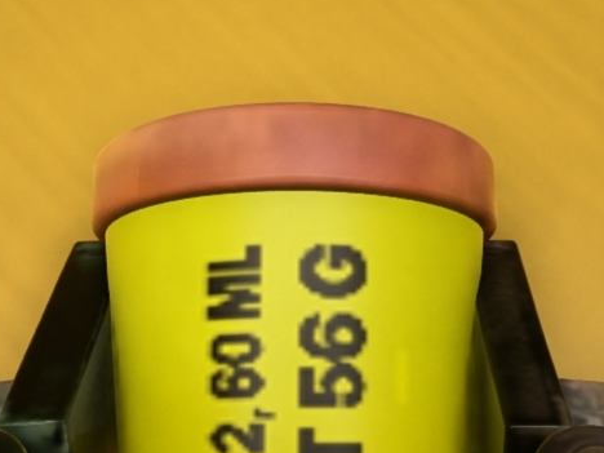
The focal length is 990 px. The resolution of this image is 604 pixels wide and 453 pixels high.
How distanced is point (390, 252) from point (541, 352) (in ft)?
0.065

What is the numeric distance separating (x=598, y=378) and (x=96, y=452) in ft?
0.243

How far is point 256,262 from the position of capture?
0.102m

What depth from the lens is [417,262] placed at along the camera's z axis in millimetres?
106

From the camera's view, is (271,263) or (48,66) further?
(48,66)

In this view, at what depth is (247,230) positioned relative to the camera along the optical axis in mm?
103

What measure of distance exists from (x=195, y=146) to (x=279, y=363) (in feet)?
0.080

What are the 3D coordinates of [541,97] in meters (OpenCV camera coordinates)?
(0.039, -0.021, 0.161)

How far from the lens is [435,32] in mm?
165

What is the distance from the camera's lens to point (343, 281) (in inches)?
4.02

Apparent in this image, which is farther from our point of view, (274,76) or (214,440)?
(274,76)

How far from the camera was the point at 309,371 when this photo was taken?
0.100 m

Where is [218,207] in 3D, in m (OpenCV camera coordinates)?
(-0.009, -0.002, 0.104)

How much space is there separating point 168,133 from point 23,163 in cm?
5.9

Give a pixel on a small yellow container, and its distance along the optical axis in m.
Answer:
[332,436], 0.100 m

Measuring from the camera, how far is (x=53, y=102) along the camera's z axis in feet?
0.531

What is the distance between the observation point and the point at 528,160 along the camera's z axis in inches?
6.17
